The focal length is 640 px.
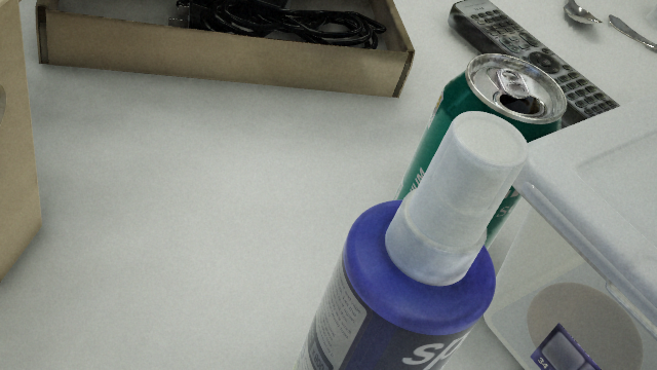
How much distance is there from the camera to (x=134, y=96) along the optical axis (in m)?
0.433

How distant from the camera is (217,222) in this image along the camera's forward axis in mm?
375

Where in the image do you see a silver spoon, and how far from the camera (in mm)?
(576,14), 684 mm

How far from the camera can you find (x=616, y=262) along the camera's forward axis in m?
0.255

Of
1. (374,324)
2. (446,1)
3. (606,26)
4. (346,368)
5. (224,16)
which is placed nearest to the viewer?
(374,324)

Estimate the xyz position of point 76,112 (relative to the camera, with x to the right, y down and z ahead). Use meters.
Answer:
(-0.160, -0.046, 0.409)

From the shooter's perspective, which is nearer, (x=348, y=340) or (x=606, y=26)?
(x=348, y=340)

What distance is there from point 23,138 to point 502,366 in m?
0.270

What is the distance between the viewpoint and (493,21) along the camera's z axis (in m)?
0.583

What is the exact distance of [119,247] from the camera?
0.347 metres

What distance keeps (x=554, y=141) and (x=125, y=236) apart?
0.748 feet

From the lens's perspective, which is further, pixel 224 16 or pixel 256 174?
pixel 224 16

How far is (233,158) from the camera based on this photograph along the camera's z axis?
414 mm

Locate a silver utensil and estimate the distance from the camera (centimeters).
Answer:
(628, 30), 68.9 centimeters

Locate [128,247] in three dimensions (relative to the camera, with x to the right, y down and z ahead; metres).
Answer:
(-0.108, 0.034, 0.348)

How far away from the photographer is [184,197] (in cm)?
38.2

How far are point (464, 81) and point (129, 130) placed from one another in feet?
0.702

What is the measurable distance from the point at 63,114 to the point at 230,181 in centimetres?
11.4

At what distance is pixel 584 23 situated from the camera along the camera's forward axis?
0.680 m
